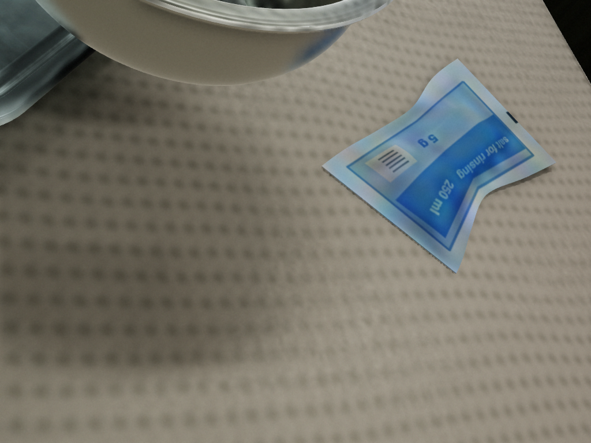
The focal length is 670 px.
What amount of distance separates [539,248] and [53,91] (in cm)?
25.7

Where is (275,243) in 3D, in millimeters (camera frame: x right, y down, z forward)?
(-9, 9, 292)

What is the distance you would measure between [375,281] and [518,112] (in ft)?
0.613

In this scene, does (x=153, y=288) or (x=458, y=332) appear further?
(x=458, y=332)

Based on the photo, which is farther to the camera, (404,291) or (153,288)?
(404,291)

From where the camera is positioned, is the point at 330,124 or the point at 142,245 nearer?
the point at 142,245

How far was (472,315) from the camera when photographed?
1.027 ft

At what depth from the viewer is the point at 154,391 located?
23.6 centimetres

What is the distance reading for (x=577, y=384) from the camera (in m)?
0.315

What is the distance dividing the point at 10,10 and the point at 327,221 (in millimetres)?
175

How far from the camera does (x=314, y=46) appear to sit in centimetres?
19.6

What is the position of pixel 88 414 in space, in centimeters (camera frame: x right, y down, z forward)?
(-6.9, 6.5, 22.3)

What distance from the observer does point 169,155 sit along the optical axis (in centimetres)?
29.6

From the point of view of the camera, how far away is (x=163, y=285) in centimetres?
26.0

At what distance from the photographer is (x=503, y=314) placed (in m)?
0.321

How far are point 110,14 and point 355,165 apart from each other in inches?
7.30

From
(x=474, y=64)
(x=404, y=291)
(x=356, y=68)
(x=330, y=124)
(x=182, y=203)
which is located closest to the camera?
(x=182, y=203)

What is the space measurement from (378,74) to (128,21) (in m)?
0.239

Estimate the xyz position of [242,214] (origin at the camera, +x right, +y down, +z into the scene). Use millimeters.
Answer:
(-24, -3, 294)

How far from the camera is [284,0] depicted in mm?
250

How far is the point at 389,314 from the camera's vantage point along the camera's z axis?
0.295m

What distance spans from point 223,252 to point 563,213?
0.213 m

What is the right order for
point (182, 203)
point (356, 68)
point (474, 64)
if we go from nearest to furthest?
1. point (182, 203)
2. point (356, 68)
3. point (474, 64)
